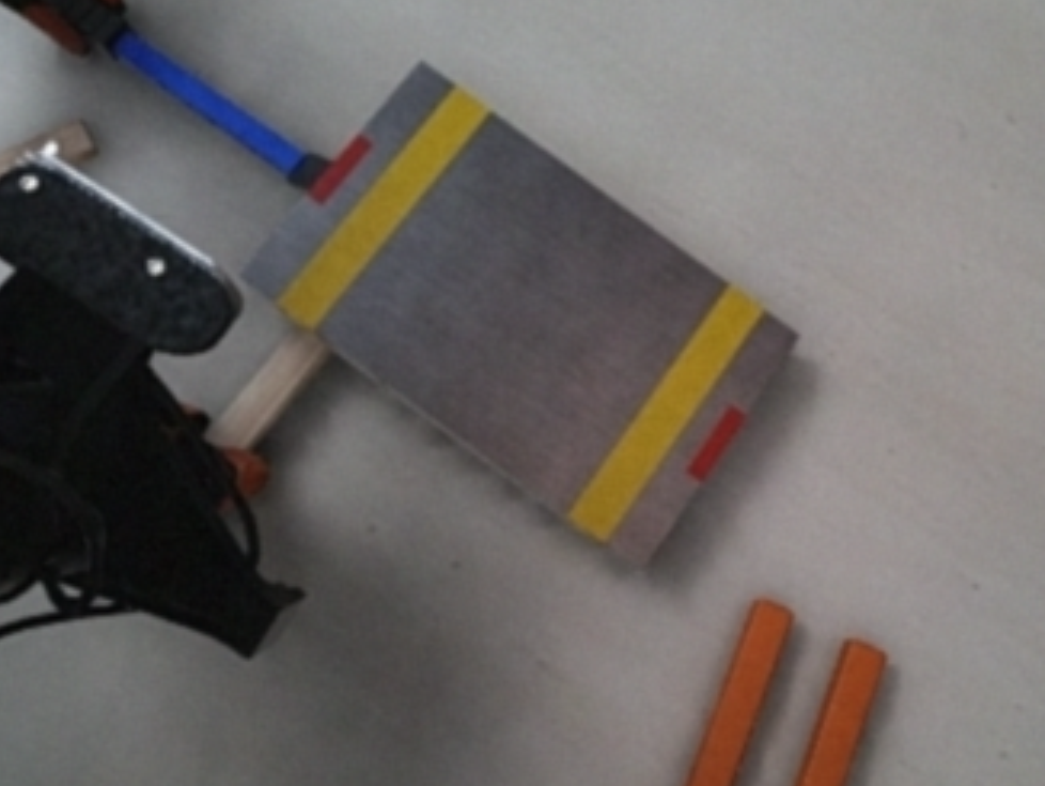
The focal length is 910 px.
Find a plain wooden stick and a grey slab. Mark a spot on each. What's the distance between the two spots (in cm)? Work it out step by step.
Plain wooden stick: pixel (299, 367), depth ≈ 38.4 cm
Grey slab: pixel (559, 364), depth ≈ 37.0 cm
Difference across the image ≈ 11.0 cm
Depth difference = 38.4 − 37.0 = 1.4 cm
Distance = √(difference across the image² + depth difference²) = √(11.0² + 1.4²) = 11.1 cm
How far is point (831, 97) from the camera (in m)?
0.44
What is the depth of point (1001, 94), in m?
0.44
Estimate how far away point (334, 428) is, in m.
0.40
